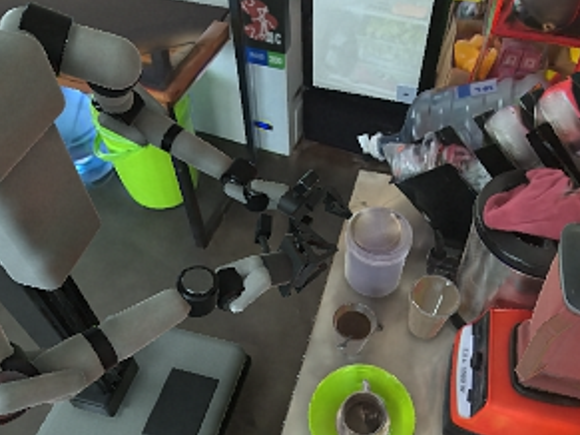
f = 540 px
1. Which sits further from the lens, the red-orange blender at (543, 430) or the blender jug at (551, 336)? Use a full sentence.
Of the blender jug at (551, 336) and the red-orange blender at (543, 430), the more remote from the camera is the red-orange blender.
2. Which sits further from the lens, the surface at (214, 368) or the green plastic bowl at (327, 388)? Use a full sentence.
Of the green plastic bowl at (327, 388) and the surface at (214, 368), the more remote from the camera is the surface at (214, 368).
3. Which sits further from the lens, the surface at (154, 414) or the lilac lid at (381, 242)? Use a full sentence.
Of the lilac lid at (381, 242) and the surface at (154, 414), the more remote from the camera is the surface at (154, 414).
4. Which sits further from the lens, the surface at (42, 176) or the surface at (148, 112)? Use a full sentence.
Of the surface at (148, 112) and the surface at (42, 176), the more remote from the camera is the surface at (148, 112).
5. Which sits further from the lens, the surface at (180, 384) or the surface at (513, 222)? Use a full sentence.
Of the surface at (513, 222) and the surface at (180, 384), the more remote from the camera is the surface at (180, 384).
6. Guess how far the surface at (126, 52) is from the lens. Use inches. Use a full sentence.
The distance between the camera and the surface at (126, 52) comes out to 33.9 inches.
